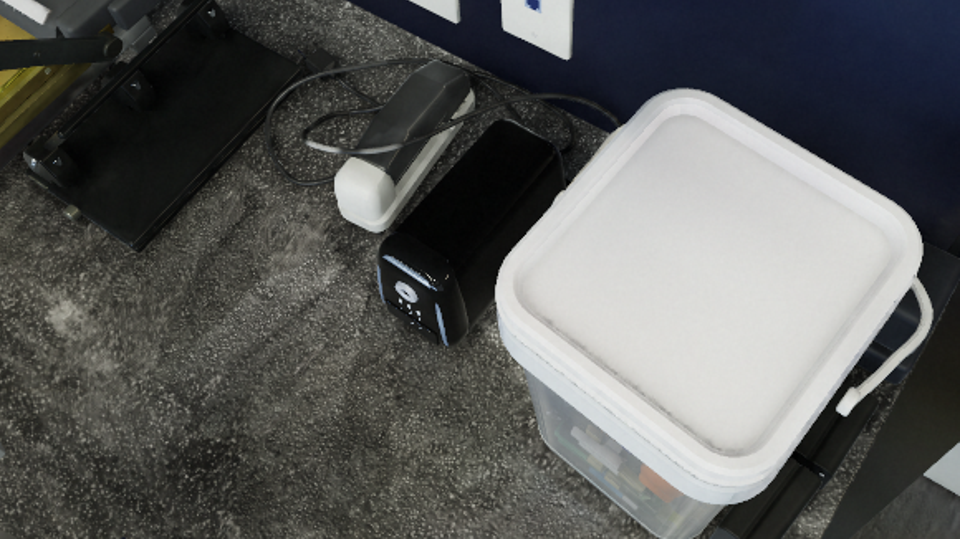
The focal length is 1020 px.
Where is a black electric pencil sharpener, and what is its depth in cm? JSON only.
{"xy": [469, 250], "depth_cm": 76.8}
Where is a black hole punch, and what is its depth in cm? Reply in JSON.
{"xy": [121, 164], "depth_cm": 94.0}
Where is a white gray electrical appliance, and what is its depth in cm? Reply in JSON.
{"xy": [363, 181], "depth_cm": 85.0}
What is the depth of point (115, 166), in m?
0.940
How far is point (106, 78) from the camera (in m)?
0.931
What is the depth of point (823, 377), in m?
0.538
